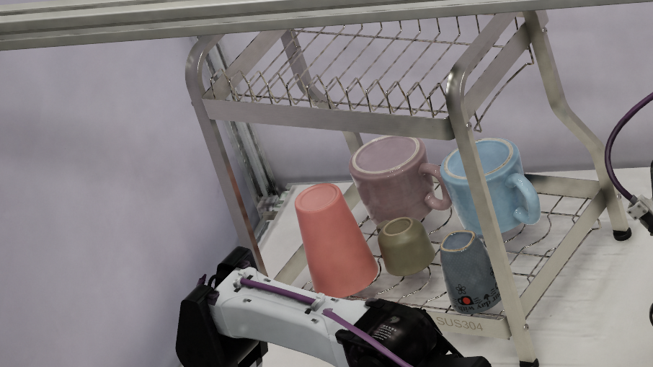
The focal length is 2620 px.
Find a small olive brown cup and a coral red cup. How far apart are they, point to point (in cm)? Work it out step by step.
Small olive brown cup: pixel (412, 247), depth ≈ 330.8 cm
Coral red cup: pixel (330, 267), depth ≈ 330.9 cm
Difference in the image plane ≈ 10.7 cm
Depth difference = 330.9 - 330.8 = 0.1 cm
Straight-line distance = √(difference in the image plane² + depth difference²) = √(10.7² + 0.1²) = 10.7 cm
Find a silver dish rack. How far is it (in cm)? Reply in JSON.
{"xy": [455, 124], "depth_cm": 299.4}
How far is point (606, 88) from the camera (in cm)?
345.4
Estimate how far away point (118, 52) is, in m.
3.409
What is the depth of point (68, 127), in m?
3.289
